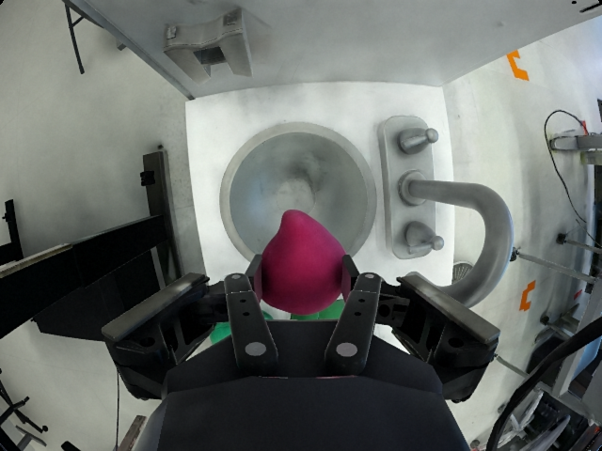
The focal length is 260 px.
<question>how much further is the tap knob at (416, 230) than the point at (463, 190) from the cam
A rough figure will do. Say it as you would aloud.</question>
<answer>Eight centimetres</answer>
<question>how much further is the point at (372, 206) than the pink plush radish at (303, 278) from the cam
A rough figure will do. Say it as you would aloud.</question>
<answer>Thirteen centimetres</answer>
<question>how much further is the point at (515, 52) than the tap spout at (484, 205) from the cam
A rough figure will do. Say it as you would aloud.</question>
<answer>Fifty-four centimetres</answer>
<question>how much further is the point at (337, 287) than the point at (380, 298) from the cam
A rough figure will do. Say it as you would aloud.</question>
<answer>Four centimetres</answer>
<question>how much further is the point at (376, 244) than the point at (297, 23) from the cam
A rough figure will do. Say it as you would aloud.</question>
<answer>Fifteen centimetres</answer>
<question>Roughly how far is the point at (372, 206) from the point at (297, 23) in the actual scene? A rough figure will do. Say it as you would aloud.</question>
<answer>Nineteen centimetres</answer>
